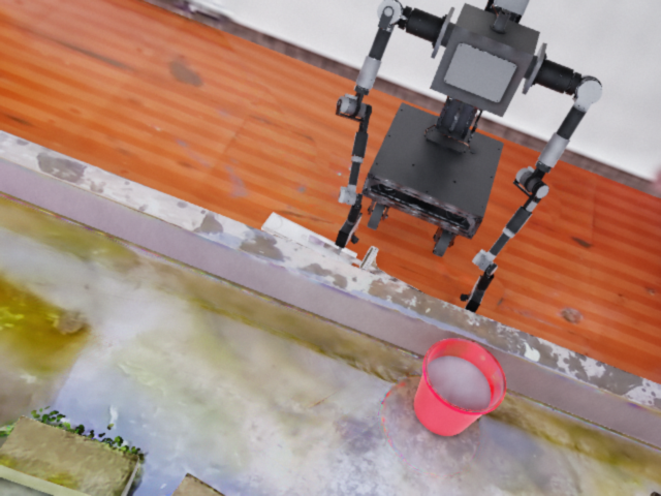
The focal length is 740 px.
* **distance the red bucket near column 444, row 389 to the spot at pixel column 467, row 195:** 0.84 metres
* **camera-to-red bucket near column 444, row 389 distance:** 2.68 metres
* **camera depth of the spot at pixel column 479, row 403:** 2.67 metres
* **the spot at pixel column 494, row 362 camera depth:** 2.70 metres
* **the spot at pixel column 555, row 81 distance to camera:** 2.68 metres
